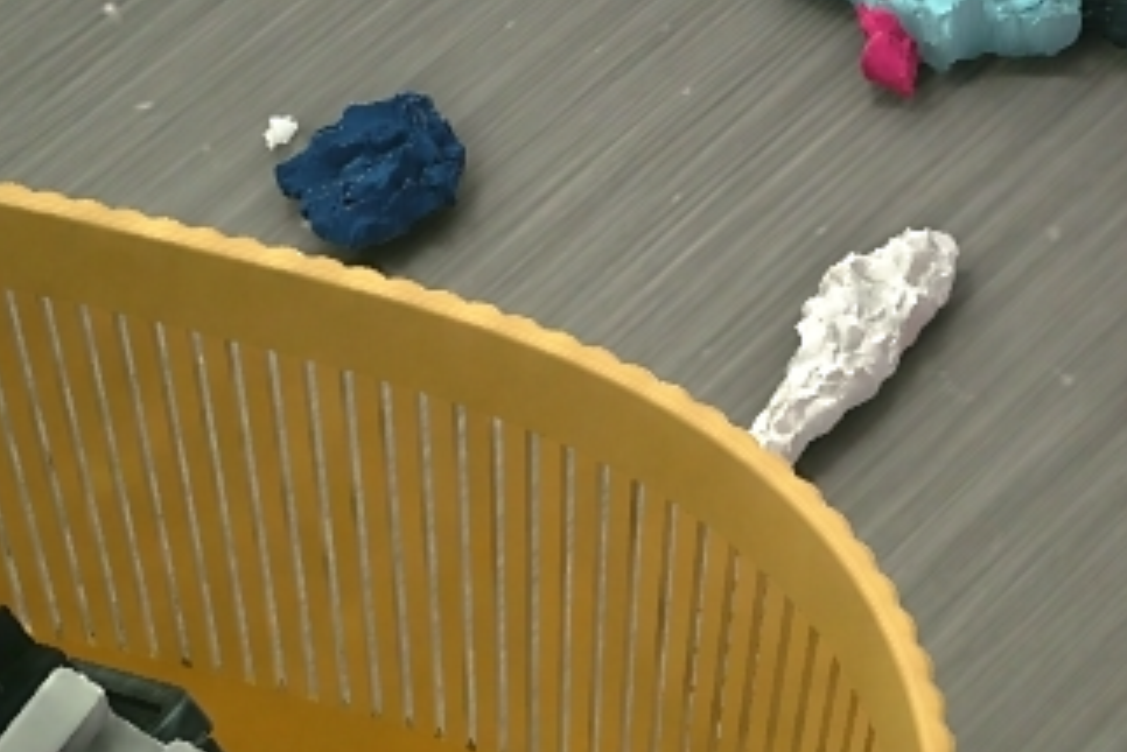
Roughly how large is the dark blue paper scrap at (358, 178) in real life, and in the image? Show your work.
Actual span ≈ 4.3 cm
Edge pixels: (299, 213), (450, 126)
Span in pixels = sqrt((450 - 299)^2 + (213 - 126)^2) = 174 px
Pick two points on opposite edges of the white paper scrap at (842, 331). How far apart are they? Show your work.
Actual span ≈ 2.6 cm
Edge pixels: (805, 303), (894, 370)
Span in pixels = sqrt((894 - 805)^2 + (370 - 303)^2) = 111 px
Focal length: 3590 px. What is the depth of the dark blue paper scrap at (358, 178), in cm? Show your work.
Distance from the camera = focal length * actual span / span in pixels = 3590 * 4.3 / 174 = 88.7 cm
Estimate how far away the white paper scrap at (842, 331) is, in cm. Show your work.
Distance from the camera = focal length * actual span / span in pixels = 3590 * 2.6 / 111 = 84.1 cm
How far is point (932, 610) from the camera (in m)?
0.789
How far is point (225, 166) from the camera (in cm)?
86.8
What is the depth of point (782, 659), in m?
0.472
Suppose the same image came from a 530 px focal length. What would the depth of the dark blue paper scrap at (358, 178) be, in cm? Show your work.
Distance from the camera = focal length * actual span / span in pixels = 530 * 4.3 / 174 = 13.1 cm
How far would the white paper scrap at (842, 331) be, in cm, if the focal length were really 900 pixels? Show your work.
Distance from the camera = focal length * actual span / span in pixels = 900 * 2.6 / 111 = 21.1 cm
